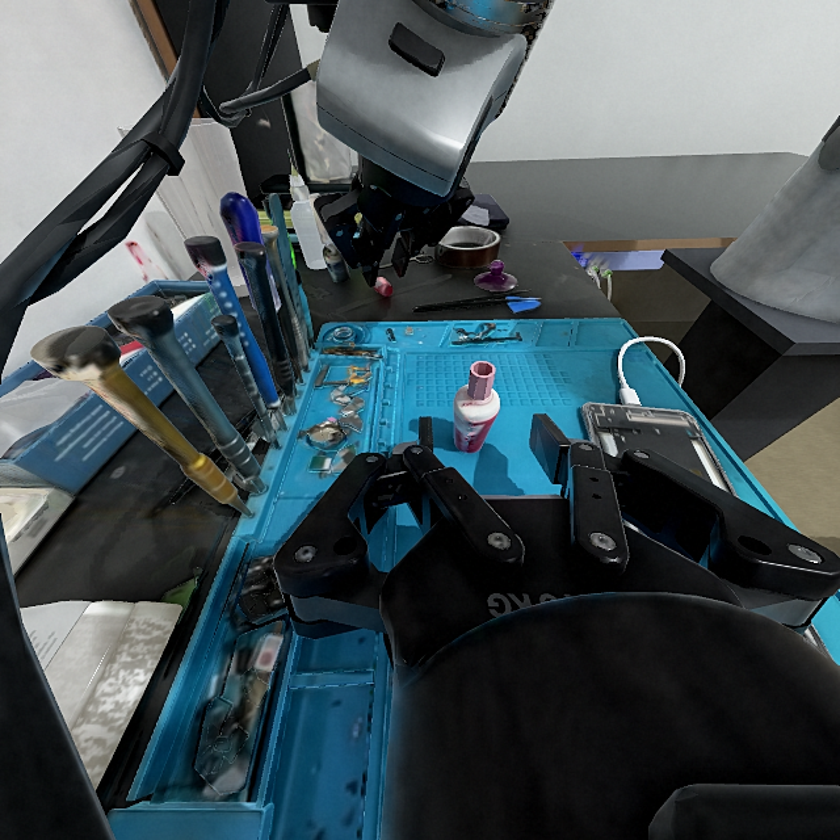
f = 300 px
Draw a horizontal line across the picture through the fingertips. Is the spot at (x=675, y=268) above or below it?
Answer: above
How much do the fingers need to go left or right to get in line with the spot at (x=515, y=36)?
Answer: right by 0.004 meters
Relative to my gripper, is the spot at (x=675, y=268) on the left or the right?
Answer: right
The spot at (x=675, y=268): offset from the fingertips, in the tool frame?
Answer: right by 0.265 meters / up by 0.095 meters / forward by 0.249 meters
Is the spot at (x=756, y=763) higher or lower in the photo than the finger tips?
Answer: lower
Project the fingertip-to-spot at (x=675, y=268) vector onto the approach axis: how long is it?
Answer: 0.249 meters
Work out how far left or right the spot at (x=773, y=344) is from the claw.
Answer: right by 0.266 meters
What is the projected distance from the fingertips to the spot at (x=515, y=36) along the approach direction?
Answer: 0.022 meters
